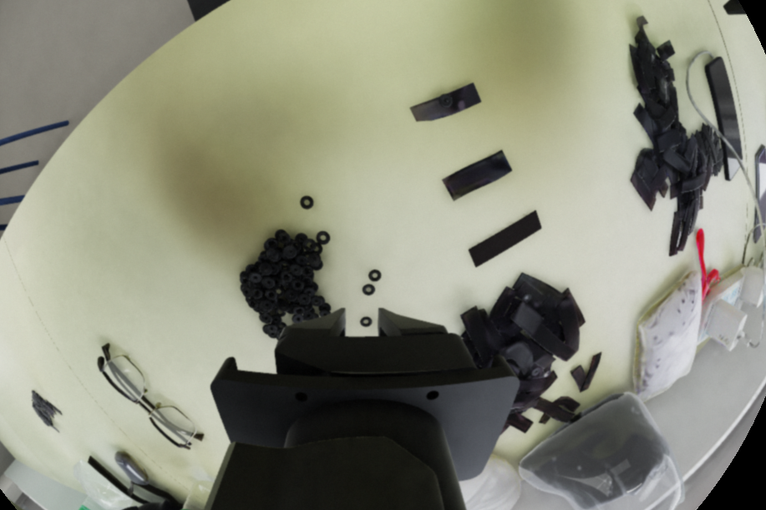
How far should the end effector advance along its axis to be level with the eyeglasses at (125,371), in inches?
About 0.4 inches.
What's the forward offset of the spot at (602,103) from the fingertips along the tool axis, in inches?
0.6 inches more.
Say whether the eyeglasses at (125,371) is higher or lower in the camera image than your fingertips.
The eyeglasses at (125,371) is lower in the camera image.
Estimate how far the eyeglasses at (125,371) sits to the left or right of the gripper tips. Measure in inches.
It comes to 9.1 inches left.
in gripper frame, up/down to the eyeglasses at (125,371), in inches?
Jog 3.6 inches down.
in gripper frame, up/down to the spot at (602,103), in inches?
Offset is 6.0 inches up.
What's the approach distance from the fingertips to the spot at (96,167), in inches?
Still 0.8 inches.
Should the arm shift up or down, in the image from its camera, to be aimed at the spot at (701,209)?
Up, in its own frame.
